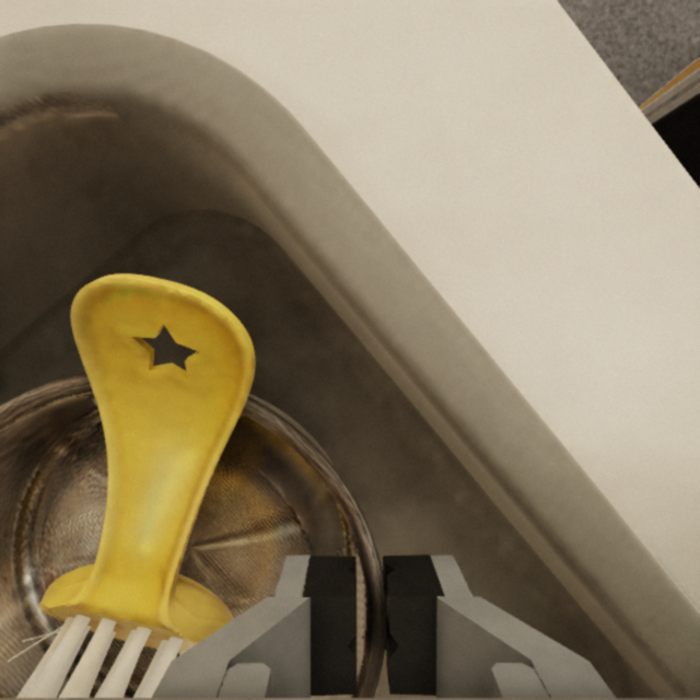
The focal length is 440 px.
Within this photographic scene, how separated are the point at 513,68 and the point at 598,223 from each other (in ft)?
0.098

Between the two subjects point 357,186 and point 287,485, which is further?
point 287,485

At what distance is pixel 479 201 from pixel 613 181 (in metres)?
0.023

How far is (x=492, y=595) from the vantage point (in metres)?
0.146

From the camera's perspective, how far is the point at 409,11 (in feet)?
0.239

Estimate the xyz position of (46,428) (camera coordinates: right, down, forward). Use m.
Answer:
(-0.069, 0.018, 0.100)

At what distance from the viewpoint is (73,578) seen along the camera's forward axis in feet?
0.283

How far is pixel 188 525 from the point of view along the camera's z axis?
8.4 centimetres

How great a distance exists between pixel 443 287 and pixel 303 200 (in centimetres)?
2.7

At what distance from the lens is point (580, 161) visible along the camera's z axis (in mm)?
75

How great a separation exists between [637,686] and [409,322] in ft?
0.496

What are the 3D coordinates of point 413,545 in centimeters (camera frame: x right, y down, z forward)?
(2.1, 6.4, 14.5)

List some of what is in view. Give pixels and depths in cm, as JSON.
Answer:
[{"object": "yellow brush", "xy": [158, 463], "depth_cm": 8.5}]

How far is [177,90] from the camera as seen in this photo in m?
0.068

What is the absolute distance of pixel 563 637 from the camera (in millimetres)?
147

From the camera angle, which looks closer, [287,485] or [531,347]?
[531,347]

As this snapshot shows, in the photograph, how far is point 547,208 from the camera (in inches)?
2.96
